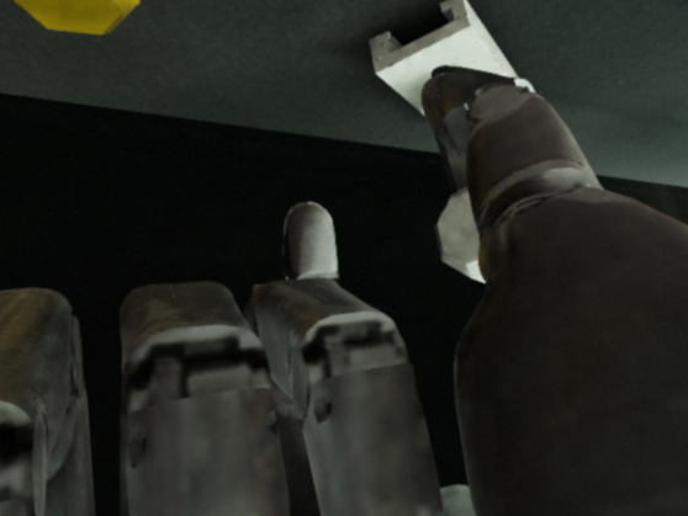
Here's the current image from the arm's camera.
The estimated depth of the spot at pixel [196, 328] from the camera is 67 millimeters.
distance from the spot at pixel [196, 328] to the spot at pixel [490, 402] is roughly 34 millimeters
The depth of the spot at pixel [470, 139] is 104 millimeters.
Going straight from the spot at pixel [220, 97] to the spot at pixel [416, 395] covers 272 millimeters.
From the viewpoint of this photo, the spot at pixel [361, 99] is 328 millimeters away.
The distance between the lens and the spot at pixel [416, 395] is 75 millimeters.
